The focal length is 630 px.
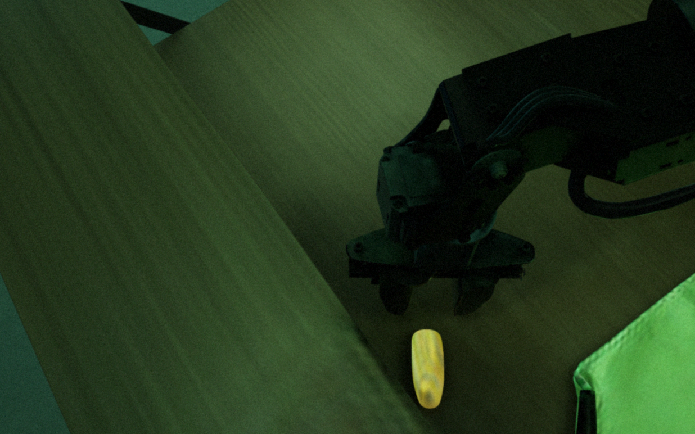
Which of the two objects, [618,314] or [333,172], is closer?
[618,314]

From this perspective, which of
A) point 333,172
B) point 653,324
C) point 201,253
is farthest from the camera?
point 333,172

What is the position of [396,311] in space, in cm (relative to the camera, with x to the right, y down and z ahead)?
(3.0, 5.7, 37.9)

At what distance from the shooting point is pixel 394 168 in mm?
265

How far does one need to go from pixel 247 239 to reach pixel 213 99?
0.764ft

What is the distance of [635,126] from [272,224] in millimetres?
164

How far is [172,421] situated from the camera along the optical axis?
26.5 centimetres

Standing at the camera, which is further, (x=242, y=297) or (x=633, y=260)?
(x=633, y=260)

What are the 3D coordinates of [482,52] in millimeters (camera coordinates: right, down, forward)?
(104, -127, 485)

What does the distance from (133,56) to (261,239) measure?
144 mm

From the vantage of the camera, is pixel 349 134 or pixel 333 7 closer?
pixel 349 134

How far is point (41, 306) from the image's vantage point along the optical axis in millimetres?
296

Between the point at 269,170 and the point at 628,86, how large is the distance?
11.55 inches

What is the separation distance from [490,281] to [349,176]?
5.79 inches

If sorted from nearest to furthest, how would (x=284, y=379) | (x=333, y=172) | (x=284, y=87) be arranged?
(x=284, y=379) → (x=333, y=172) → (x=284, y=87)

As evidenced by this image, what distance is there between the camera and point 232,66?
511 mm

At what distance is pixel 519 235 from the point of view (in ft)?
1.36

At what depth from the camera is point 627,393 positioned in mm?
362

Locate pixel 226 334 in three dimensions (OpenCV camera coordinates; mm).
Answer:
(-53, 52, 278)

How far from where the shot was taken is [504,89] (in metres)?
0.23

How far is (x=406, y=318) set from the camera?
0.40 meters

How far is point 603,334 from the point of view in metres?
0.38

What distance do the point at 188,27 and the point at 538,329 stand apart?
0.37m
